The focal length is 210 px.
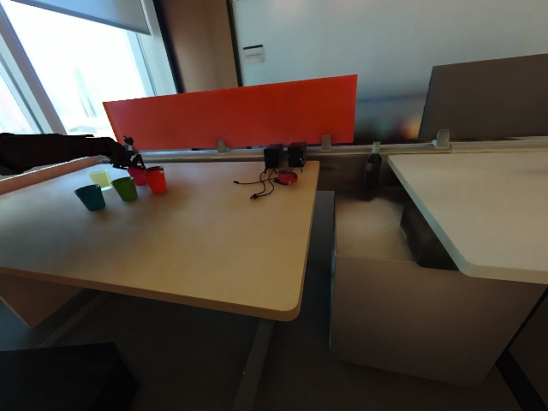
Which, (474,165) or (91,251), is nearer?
(91,251)

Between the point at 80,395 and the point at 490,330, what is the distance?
53.40 inches

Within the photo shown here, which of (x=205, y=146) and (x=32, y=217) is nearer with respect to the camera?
(x=32, y=217)

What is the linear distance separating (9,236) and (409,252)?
127.8cm

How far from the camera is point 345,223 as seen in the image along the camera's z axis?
2.773ft

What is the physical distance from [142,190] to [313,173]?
0.781 m

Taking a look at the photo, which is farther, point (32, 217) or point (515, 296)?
point (32, 217)

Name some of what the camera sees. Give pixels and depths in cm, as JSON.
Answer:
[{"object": "black box", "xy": [294, 150], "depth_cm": 102.8}, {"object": "bottle", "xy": [370, 177], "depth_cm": 107.2}, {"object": "green plastic cup", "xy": [125, 191], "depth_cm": 83.9}, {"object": "red plastic cup", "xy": [157, 181], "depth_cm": 88.1}, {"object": "yellow plastic cup", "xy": [98, 179], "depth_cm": 97.8}]

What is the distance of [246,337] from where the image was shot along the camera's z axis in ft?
3.541

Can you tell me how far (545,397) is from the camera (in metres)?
0.790

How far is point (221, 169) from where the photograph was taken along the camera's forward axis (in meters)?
1.163

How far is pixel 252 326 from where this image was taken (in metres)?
1.129

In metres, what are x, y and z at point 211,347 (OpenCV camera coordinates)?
(-0.312, 0.695, 1.053)

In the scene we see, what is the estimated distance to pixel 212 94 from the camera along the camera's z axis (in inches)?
46.35

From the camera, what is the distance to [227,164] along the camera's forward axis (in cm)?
122.9

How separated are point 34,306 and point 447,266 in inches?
79.00

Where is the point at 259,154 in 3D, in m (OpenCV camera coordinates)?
(-0.085, -0.297, 1.238)

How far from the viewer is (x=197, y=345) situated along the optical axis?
106.6cm
